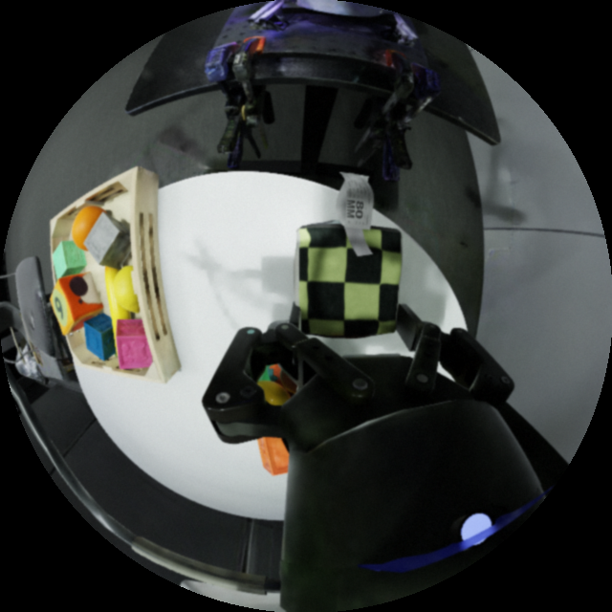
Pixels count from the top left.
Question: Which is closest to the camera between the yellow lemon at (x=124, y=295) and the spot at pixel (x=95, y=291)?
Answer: yellow lemon at (x=124, y=295)

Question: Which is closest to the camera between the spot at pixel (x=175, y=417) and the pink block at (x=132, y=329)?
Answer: pink block at (x=132, y=329)

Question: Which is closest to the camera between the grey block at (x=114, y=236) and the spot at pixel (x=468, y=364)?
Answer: spot at pixel (x=468, y=364)

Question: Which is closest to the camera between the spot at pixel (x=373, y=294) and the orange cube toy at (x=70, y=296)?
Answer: spot at pixel (x=373, y=294)

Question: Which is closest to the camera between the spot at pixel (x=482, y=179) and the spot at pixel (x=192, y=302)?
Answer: spot at pixel (x=192, y=302)

